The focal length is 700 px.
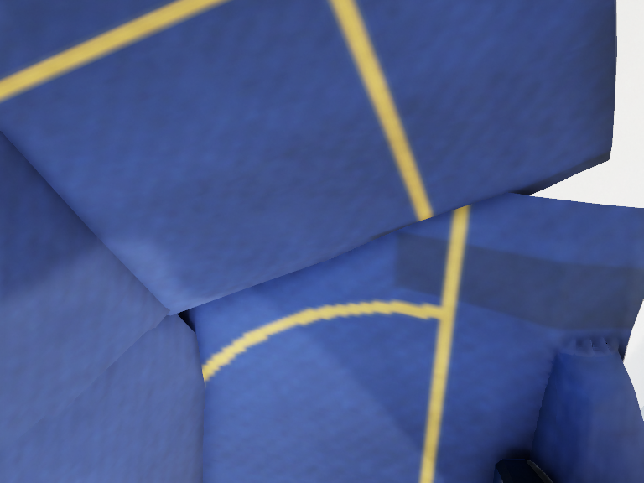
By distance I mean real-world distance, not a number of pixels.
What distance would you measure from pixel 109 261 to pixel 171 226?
11mm

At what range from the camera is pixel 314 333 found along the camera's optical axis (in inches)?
4.80

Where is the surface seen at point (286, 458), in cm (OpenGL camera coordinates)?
(-0.7, -4.2, -13.5)

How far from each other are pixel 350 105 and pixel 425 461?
0.070 metres

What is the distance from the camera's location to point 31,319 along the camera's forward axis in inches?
3.73

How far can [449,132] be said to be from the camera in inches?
3.71

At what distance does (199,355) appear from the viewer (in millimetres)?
130

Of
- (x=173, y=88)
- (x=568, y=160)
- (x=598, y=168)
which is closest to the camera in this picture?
(x=173, y=88)

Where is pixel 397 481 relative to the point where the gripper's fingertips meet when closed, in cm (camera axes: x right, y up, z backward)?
(-2.6, 0.0, -1.0)

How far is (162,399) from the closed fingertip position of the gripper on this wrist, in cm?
7.1

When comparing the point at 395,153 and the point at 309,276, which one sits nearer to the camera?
the point at 395,153

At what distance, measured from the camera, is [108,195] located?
0.093m

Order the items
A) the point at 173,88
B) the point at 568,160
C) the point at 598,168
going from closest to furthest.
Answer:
1. the point at 173,88
2. the point at 568,160
3. the point at 598,168

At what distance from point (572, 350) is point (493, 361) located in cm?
1.3

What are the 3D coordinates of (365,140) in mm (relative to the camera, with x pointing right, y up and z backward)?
(6, 13, -93)

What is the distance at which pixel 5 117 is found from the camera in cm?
8.1

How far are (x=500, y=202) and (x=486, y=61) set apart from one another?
26mm

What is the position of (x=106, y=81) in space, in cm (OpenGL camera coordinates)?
(-2.4, 1.8, -7.9)

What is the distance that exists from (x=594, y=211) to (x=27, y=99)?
0.257 ft

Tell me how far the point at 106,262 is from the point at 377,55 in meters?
0.049

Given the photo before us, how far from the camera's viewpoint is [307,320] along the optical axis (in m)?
0.121

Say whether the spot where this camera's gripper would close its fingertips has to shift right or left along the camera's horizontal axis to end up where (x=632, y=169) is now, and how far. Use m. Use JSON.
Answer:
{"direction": "right", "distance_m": 0.073}

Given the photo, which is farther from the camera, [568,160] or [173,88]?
[568,160]

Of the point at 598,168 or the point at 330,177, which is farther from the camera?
the point at 598,168

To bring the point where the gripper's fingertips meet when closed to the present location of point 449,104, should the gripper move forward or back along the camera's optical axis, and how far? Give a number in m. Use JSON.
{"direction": "back", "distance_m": 0.029}

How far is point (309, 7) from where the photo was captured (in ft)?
0.250

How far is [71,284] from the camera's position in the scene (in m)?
0.097
